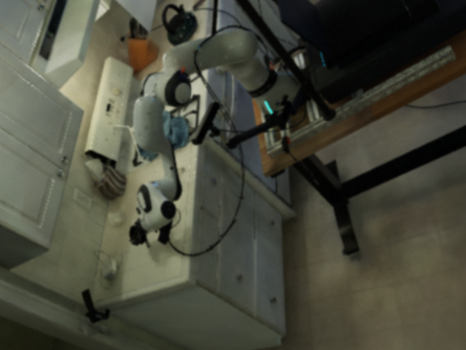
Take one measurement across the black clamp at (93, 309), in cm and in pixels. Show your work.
True span ≈ 14.1 cm
Opposite edges: (82, 298), (103, 319)
Apparent span = √((103 − 82)² + (319 − 298)²) = 30 px
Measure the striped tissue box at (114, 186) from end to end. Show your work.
True span ≈ 14.8 cm
Opposite edges: (100, 176), (123, 193)
Apparent span = √((123 − 100)² + (193 − 176)²) = 29 px
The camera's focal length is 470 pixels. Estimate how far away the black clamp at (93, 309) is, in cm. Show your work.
Distance = focal length × true span ÷ apparent span = 470 × 14.1 ÷ 30 = 220.9 cm
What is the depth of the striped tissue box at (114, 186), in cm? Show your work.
Distance = focal length × true span ÷ apparent span = 470 × 14.8 ÷ 29 = 239.9 cm
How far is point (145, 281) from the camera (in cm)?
208.8
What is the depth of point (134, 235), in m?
1.996
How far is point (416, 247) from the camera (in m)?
2.294
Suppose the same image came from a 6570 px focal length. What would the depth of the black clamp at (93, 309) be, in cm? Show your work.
Distance = focal length × true span ÷ apparent span = 6570 × 14.1 ÷ 30 = 3087.9 cm
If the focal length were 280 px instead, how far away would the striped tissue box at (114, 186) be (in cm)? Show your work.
Distance = focal length × true span ÷ apparent span = 280 × 14.8 ÷ 29 = 142.9 cm
